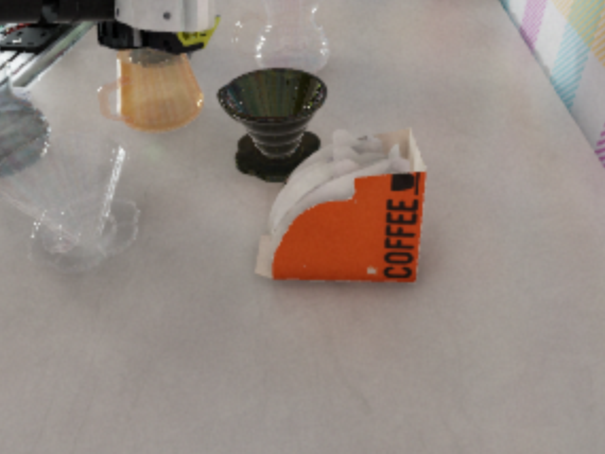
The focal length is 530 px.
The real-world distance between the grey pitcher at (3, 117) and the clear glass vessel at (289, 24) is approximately 35.2 cm.
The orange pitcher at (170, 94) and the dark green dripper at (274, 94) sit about 12.1 cm from each other.
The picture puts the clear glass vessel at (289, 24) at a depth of 66.4 cm.
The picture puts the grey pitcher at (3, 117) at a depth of 53.6 cm.
